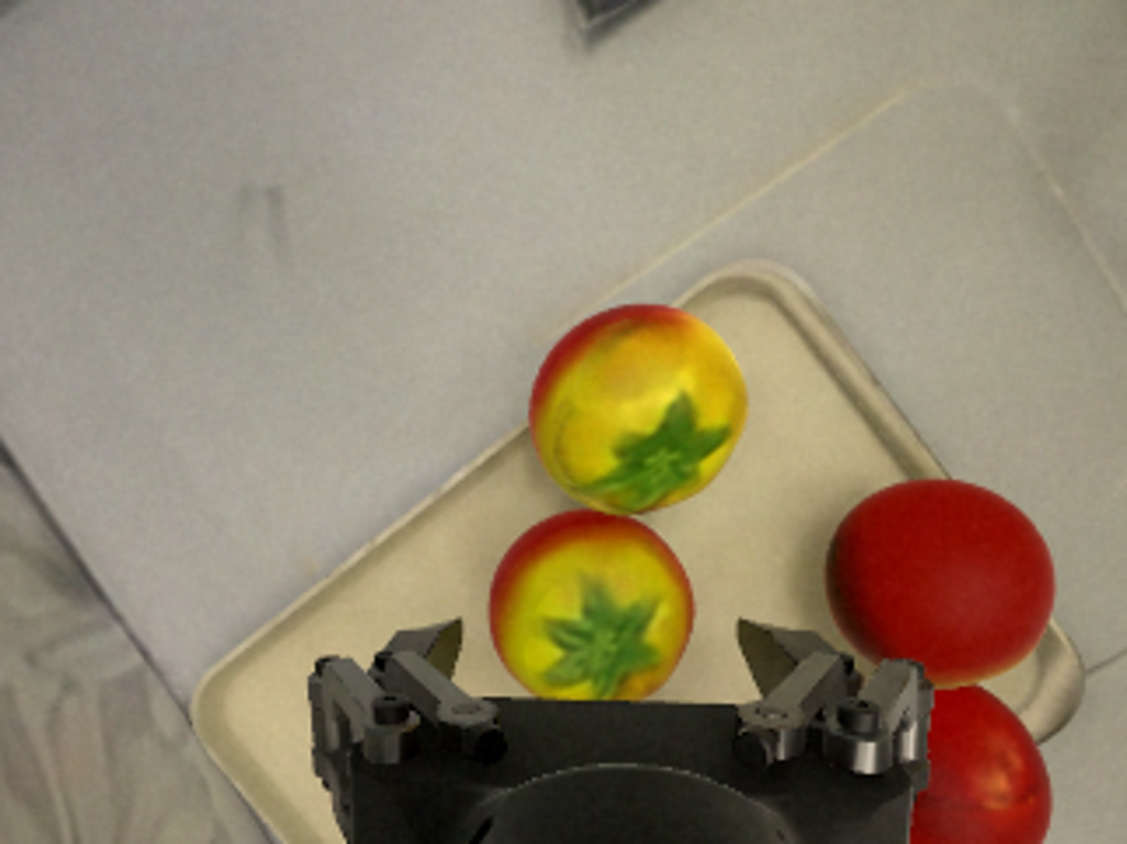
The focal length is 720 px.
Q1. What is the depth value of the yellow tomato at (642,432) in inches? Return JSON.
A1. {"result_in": 8.7}

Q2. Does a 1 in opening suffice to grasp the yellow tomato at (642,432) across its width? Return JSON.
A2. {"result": false}

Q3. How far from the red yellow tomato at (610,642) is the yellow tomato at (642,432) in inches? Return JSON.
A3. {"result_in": 2.7}

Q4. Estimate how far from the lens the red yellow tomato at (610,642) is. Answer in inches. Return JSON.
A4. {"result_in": 9.3}

